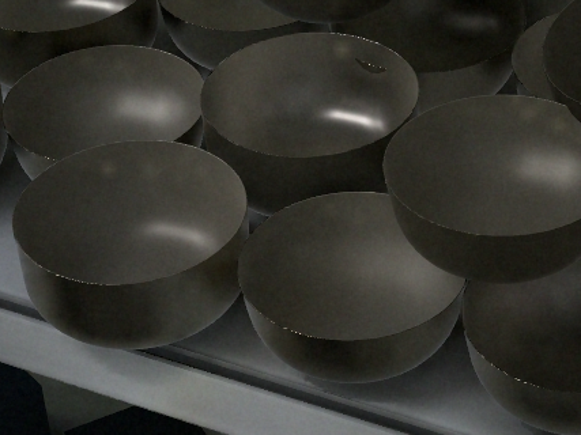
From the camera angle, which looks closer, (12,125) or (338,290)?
(338,290)

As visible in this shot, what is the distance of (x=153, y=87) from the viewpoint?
1.220m

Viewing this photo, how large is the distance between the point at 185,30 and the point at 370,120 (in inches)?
5.53

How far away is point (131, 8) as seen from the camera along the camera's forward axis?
122.5cm

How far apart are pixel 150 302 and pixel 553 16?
353 mm

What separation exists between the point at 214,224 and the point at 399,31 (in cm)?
23.9

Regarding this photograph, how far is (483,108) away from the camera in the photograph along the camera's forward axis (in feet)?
3.497

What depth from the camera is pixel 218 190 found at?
1.101 m

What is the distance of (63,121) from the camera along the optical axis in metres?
1.214

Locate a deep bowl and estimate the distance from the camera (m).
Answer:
[159,214], 1.123 m

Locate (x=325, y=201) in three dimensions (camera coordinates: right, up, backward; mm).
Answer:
(20, 9, -1083)

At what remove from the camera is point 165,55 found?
3.960ft

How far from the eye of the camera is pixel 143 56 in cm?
121.5

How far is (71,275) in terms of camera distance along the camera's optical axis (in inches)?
43.19

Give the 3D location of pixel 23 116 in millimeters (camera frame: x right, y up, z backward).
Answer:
(-165, 63, -1196)

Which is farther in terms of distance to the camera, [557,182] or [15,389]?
[15,389]

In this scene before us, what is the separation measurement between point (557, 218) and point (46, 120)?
34.5 centimetres

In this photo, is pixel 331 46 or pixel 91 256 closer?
pixel 91 256
